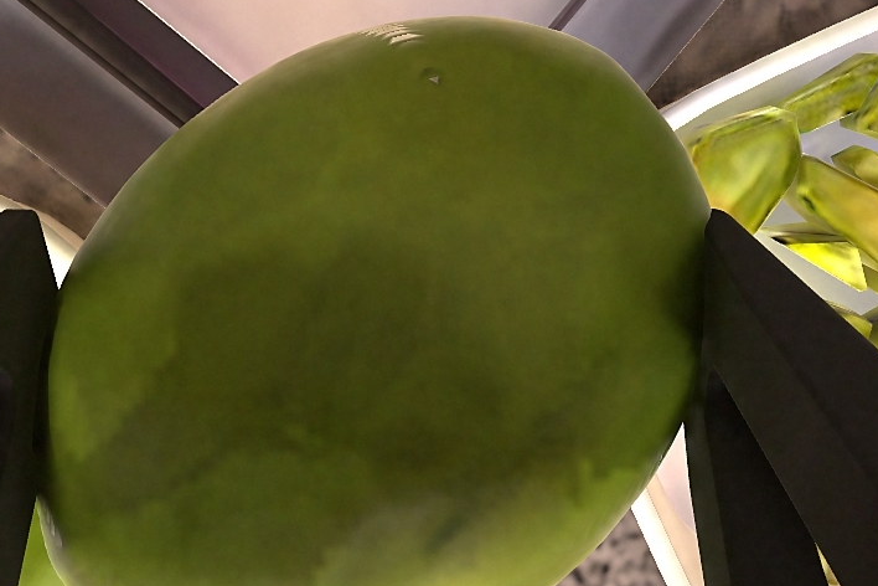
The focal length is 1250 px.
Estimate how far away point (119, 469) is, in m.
0.10
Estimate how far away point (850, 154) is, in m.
0.26
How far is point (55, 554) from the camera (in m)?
0.11
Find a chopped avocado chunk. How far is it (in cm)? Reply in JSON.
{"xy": [809, 240], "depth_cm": 25.4}
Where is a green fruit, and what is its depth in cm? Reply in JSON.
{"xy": [366, 288], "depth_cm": 9.4}
